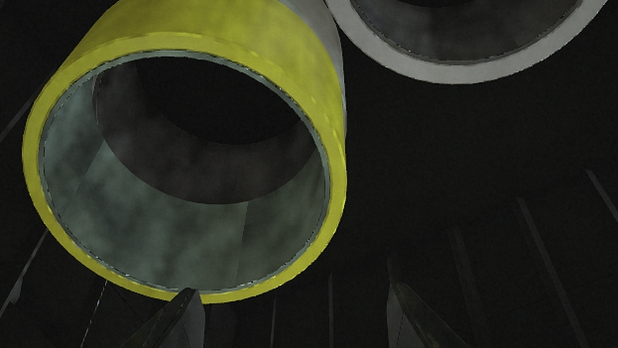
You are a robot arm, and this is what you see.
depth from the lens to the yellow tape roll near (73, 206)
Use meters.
0.198 meters
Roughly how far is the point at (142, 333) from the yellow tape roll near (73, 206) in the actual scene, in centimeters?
9.6 centimeters
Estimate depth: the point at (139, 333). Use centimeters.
11.2 centimeters
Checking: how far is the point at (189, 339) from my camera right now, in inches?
5.1 inches
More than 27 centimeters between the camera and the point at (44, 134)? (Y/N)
N
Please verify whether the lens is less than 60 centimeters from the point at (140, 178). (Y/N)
Y
